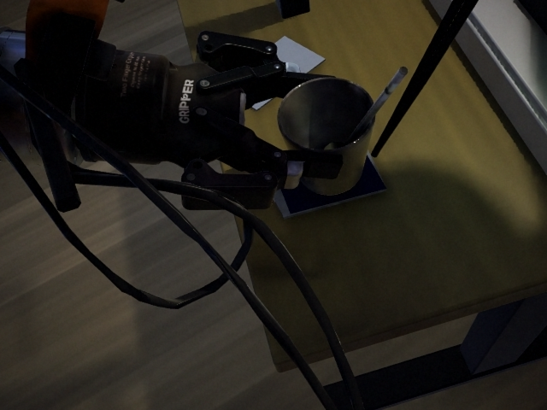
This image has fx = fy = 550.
Question: I want the depth gap: how far behind the thin rod located at (387, 93) is the surface at (227, 247)? (in inches) Digits only.
Answer: 42.2

Question: Depth estimate for the surface at (95, 149), please. (in inches) Digits only.
Answer: 8.2

Question: camera to the surface at (245, 62) distance pls
(in inches) Digits only.
Answer: 16.7

Question: What distance is there between the thin rod located at (387, 93) and the surface at (95, 149)? (in inches) Digits only.
Answer: 7.3

Question: camera to the surface at (385, 112) distance pls
(in inches) Digits only.
Answer: 18.8

Question: State how much farther from the camera the surface at (375, 385) is than the surface at (431, 267). (in inches) Digits only.
Answer: 26.3

Question: From this vantage point, how far off is the surface at (446, 55)? (in inches) Digits only.
Answer: 19.8

Question: I need the actual distance from the surface at (431, 267) to the surface at (446, 55), not the on-screen one. (in inches) Digits only.
Answer: 8.5

